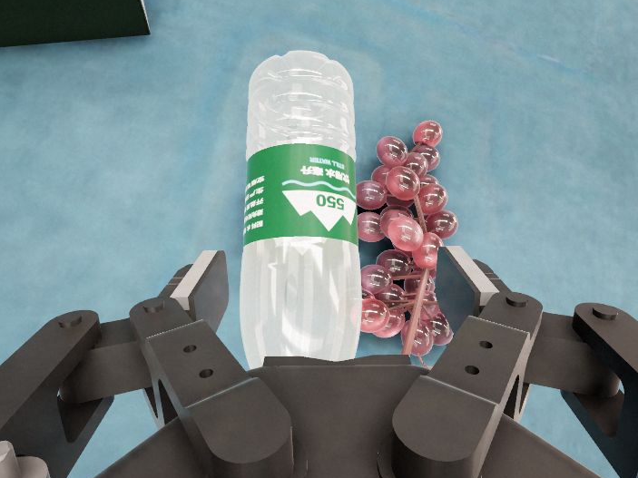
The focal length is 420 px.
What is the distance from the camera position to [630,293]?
316mm

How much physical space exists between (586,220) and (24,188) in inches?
15.17

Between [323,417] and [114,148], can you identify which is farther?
[114,148]

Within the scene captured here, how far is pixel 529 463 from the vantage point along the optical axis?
0.065m

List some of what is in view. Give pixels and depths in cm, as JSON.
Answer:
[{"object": "clear water bottle", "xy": [315, 141], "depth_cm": 21.4}, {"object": "red grapes", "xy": [430, 326], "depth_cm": 25.5}]

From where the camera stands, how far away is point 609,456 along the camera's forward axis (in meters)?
0.091

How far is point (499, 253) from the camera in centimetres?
29.8

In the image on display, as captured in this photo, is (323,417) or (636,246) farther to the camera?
(636,246)

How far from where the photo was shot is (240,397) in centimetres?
6.7

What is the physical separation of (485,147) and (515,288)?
0.355 feet

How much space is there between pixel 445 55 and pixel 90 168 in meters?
0.275

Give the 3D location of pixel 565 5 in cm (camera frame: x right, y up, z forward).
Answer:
(23.2, 22.0, 37.9)

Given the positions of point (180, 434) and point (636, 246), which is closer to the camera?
point (180, 434)

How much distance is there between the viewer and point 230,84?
11.05 inches

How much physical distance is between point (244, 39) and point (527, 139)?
0.763 ft

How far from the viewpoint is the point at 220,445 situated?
0.192ft

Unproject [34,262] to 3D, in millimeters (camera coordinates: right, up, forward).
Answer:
(-155, -12, 229)

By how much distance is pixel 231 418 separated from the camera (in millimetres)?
63
